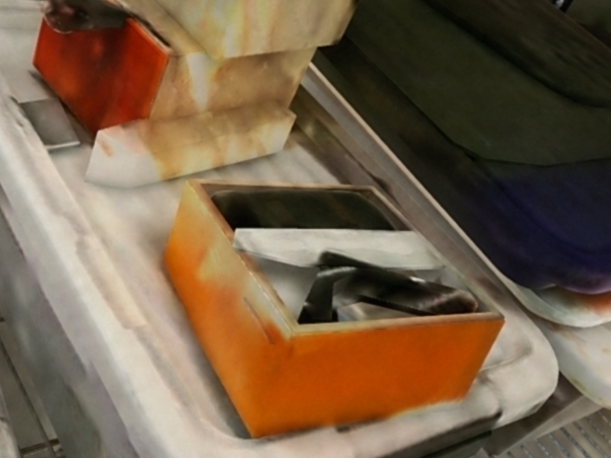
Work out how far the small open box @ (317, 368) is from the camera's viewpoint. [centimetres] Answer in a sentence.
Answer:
The small open box @ (317, 368) appears at a camera distance of 37.6 cm.
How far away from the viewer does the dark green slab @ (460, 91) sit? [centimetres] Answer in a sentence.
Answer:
The dark green slab @ (460, 91) lies at roughly 61.6 cm from the camera.
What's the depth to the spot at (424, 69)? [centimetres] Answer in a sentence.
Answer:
The distance from the camera to the spot at (424, 69) is 61.8 cm.
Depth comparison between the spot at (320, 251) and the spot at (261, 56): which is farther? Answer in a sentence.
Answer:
Comparing the spot at (261, 56) and the spot at (320, 251), the more distant object is the spot at (261, 56).
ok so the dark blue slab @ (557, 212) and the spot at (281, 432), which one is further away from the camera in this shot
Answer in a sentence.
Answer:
Measured from the camera, the farther of the dark blue slab @ (557, 212) and the spot at (281, 432) is the dark blue slab @ (557, 212).
